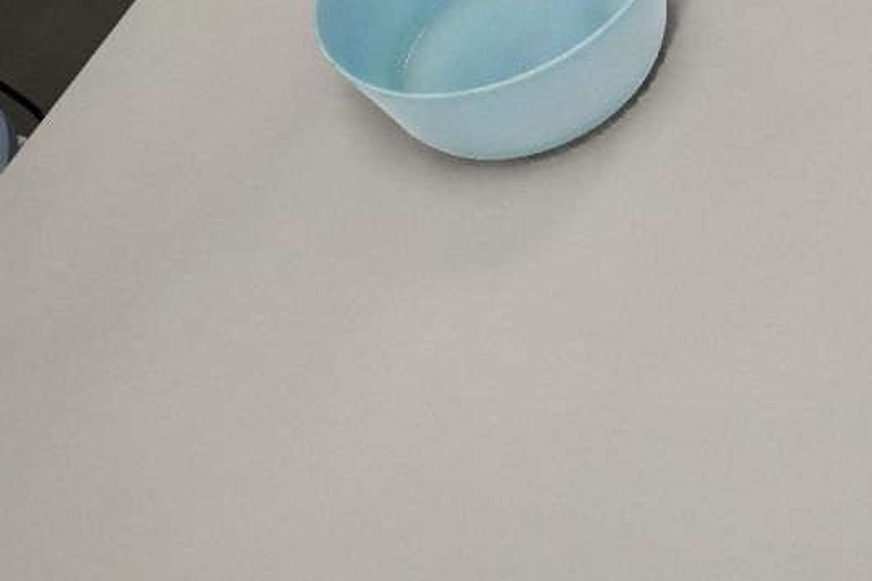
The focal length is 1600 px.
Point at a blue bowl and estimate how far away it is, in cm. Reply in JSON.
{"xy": [453, 9], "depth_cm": 57.0}
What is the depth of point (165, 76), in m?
0.600
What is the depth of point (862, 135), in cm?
48.4
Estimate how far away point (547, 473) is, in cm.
43.3
